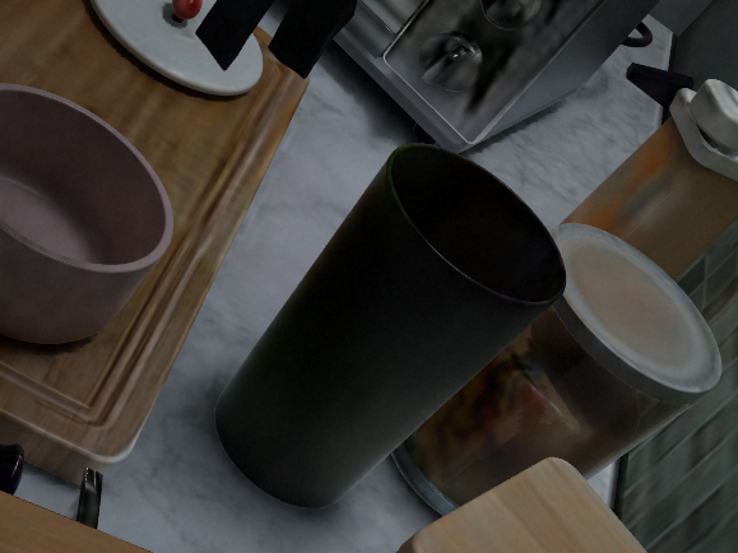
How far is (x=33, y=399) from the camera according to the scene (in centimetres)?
69.1

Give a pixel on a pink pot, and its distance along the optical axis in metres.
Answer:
(8, 235), 0.665 metres

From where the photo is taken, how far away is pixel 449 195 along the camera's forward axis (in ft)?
2.480

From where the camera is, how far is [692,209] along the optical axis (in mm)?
981

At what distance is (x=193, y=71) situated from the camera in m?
0.922

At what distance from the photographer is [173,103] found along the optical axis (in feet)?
2.978

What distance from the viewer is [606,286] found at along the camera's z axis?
0.796 m

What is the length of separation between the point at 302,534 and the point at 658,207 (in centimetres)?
33.1

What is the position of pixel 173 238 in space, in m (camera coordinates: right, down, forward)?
(-0.096, -0.018, 0.824)

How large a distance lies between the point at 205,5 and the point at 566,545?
475 mm

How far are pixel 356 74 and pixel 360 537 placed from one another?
406mm

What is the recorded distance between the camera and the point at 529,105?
112.2 cm

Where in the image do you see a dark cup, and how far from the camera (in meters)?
(347, 365), 0.715 meters

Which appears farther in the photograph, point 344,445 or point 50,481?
point 344,445

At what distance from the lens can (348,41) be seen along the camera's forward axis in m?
1.072

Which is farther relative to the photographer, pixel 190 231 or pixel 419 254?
pixel 190 231

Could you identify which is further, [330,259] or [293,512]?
[293,512]

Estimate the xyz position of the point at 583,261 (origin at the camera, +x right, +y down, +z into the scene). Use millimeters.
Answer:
(102, -7, 800)

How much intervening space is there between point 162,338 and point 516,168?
0.439 metres
